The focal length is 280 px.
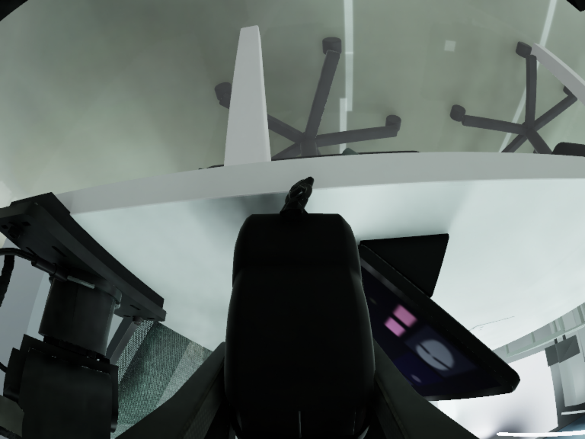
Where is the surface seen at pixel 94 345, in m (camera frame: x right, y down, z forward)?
(-0.151, 0.096, 0.165)

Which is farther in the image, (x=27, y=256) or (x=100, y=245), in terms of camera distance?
(x=100, y=245)

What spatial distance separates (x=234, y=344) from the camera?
66mm

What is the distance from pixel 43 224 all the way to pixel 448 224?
0.266m

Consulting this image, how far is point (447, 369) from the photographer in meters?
0.168

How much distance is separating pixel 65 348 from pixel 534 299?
67.1cm

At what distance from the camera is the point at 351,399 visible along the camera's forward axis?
0.198ft

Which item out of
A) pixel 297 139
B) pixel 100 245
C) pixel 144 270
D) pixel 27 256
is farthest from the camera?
pixel 297 139

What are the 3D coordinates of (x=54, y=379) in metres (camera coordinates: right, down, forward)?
(-0.155, 0.104, 0.117)

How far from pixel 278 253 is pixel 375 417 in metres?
0.062

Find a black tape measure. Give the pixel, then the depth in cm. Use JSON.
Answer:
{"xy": [282, 289], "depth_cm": 7.5}

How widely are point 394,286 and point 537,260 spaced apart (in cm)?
22.6

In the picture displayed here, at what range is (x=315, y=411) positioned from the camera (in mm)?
61

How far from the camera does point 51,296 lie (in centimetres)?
16.1

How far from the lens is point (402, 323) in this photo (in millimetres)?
185

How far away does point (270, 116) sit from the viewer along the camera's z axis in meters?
0.812

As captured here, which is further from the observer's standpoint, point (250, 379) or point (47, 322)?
point (47, 322)

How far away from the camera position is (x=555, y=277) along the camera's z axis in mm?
298
